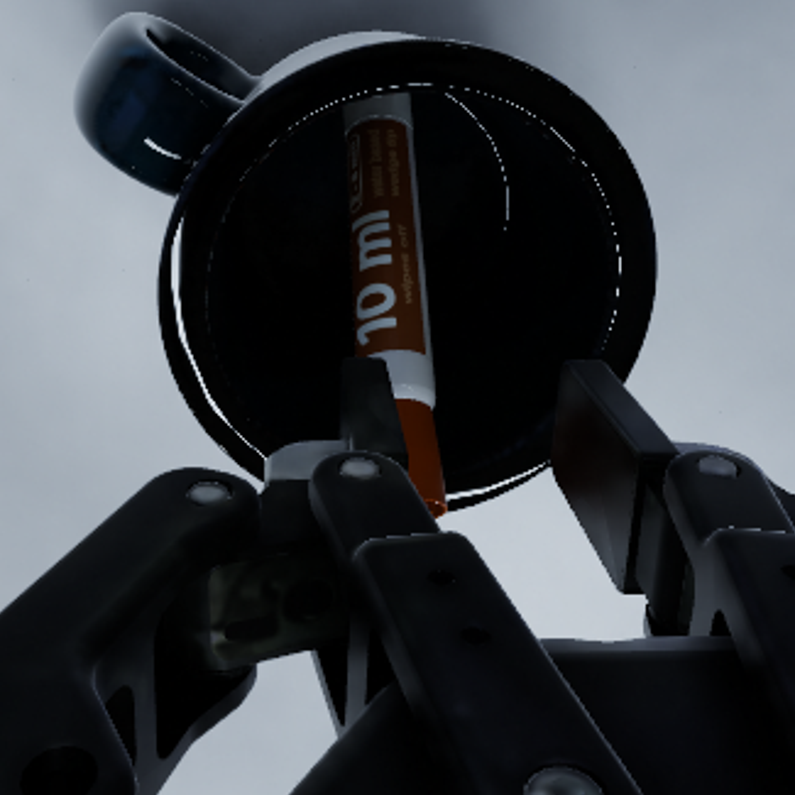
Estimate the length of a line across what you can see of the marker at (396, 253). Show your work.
Actual size ≈ 1.7 cm
Opposite edges: (349, 257), (422, 251)
Size in the image = sqrt((422 - 349)^2 + (257 - 251)^2) = 73 px
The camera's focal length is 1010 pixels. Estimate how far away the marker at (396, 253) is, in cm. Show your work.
Depth = focal length * actual size / size in the image = 1010 * 1.7 / 73 = 23.5 cm
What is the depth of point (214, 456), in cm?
31.9
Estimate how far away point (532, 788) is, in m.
0.07
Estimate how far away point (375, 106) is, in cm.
25.2
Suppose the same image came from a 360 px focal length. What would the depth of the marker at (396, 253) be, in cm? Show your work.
Depth = focal length * actual size / size in the image = 360 * 1.7 / 73 = 8.4 cm
